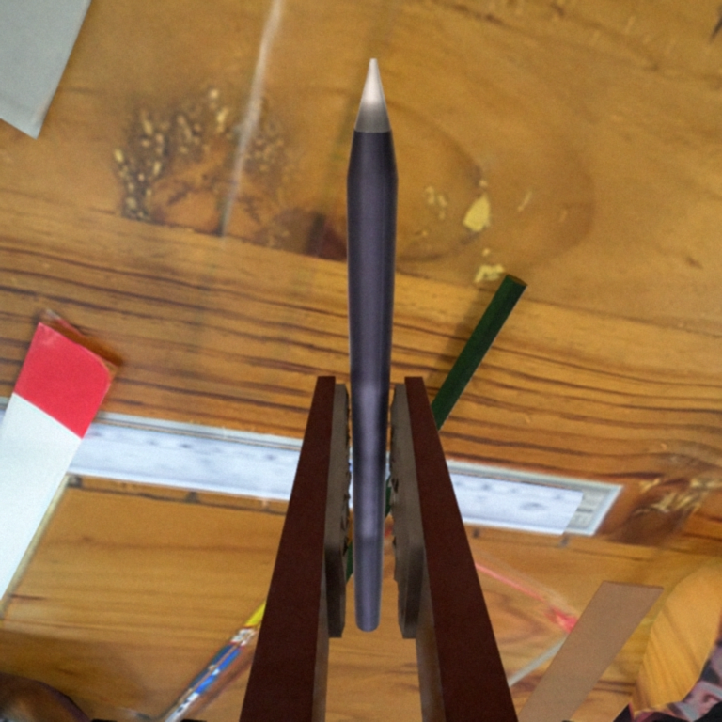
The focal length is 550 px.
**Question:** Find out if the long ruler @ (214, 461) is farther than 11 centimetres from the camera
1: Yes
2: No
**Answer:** 1

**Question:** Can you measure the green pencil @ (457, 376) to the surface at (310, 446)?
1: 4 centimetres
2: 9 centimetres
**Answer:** 2

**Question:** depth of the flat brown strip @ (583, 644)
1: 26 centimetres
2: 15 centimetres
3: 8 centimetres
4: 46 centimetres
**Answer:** 1

